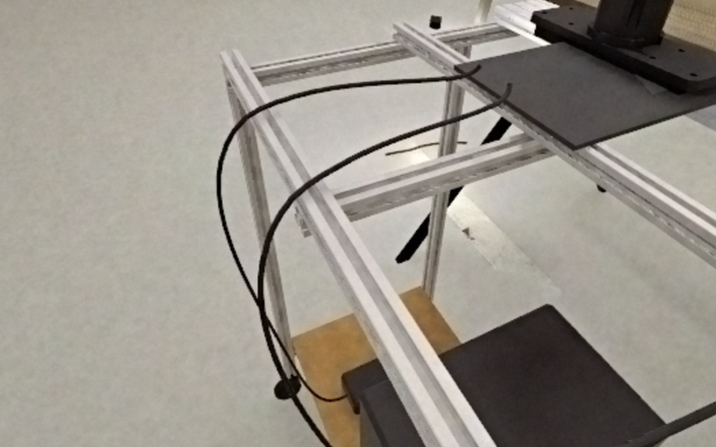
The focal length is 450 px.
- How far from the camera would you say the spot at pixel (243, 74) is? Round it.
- 0.44 m
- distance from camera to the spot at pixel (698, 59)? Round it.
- 0.40 m
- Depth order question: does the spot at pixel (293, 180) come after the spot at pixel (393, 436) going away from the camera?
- no
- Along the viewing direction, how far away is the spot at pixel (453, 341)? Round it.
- 0.84 m
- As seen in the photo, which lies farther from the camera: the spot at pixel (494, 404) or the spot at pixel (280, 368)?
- the spot at pixel (494, 404)
